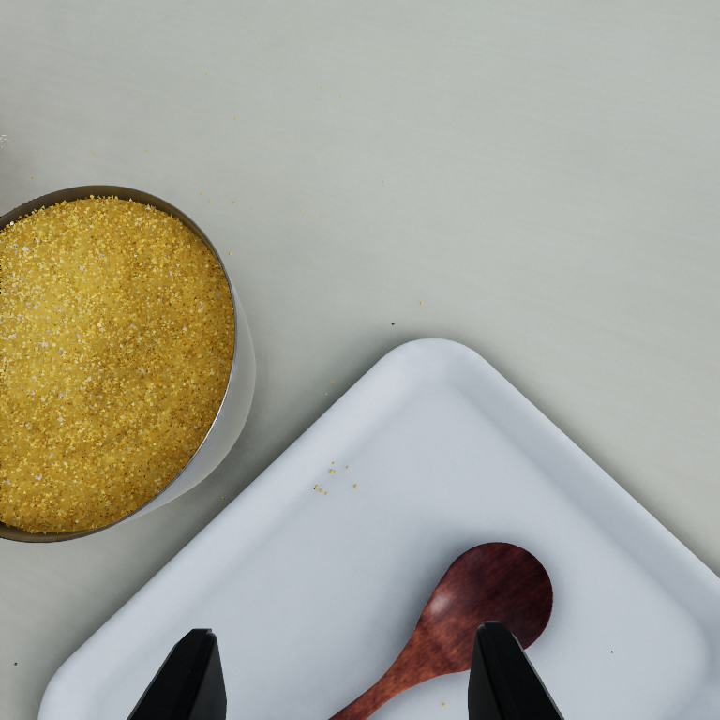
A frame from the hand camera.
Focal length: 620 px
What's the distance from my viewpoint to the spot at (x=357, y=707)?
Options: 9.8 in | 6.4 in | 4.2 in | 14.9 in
9.8 in
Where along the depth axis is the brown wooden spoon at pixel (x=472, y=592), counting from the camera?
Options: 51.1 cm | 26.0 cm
26.0 cm
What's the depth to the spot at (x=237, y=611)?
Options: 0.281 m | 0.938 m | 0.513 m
0.281 m
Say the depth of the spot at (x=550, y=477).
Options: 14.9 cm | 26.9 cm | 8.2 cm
26.9 cm
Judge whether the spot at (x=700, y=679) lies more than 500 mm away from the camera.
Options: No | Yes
No
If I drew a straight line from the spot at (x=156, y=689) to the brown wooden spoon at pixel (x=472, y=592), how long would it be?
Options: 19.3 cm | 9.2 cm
19.3 cm
